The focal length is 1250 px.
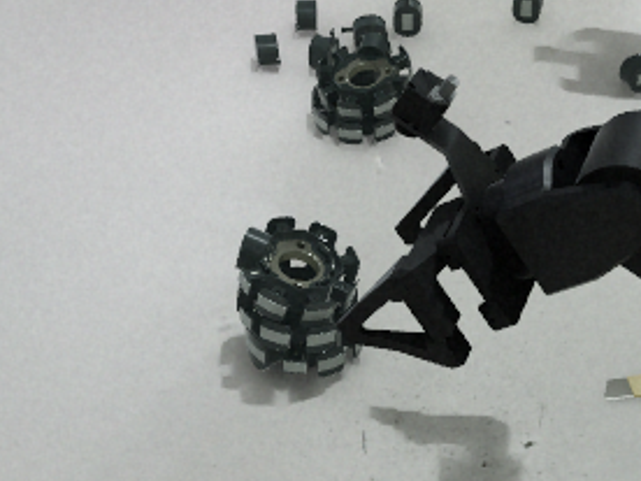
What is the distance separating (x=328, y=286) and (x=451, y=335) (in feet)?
0.587

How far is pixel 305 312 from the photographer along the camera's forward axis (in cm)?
83.7

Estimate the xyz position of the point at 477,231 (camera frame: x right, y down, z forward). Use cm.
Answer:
(8.6, -0.5, 68.0)

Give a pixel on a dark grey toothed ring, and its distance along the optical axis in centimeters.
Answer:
(286,298), 84.9 centimeters

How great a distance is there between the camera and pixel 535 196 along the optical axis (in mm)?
648

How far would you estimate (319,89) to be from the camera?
1.094m

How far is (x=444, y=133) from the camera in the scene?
686 mm

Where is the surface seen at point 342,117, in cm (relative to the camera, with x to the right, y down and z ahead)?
(2.0, -10.7, 109.3)

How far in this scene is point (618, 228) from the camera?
63.2cm

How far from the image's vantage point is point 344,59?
1.119 metres

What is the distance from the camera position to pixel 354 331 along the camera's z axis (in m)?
0.720

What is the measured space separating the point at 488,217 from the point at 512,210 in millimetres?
31

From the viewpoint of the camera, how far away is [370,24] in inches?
47.39
